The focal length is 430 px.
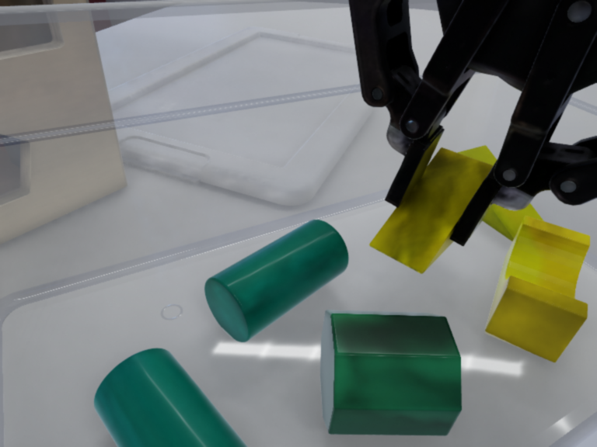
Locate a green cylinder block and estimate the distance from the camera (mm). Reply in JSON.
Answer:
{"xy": [249, 289], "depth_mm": 165}

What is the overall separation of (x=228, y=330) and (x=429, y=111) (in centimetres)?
11.8

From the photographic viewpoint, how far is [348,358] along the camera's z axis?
132 millimetres

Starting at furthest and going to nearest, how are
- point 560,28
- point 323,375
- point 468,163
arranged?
point 468,163
point 323,375
point 560,28

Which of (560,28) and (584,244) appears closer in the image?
(560,28)

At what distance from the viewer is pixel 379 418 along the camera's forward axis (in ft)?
0.44

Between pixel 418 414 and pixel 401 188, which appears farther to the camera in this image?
pixel 401 188

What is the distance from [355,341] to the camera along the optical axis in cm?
13.6

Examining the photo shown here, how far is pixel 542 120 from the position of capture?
0.454 ft

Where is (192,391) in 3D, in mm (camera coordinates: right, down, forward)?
(-34, 53, 137)

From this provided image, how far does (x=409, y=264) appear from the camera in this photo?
19.0cm

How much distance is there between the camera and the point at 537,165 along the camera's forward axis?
0.514 feet

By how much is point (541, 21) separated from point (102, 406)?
17.9cm

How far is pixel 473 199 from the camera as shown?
0.18m

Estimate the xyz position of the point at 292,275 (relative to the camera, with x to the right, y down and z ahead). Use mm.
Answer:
(-2, 21, 176)

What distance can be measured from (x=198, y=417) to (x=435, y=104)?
0.14m

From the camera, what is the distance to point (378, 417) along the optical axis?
133 mm

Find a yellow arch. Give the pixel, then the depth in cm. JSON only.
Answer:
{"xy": [530, 314], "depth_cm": 17.4}
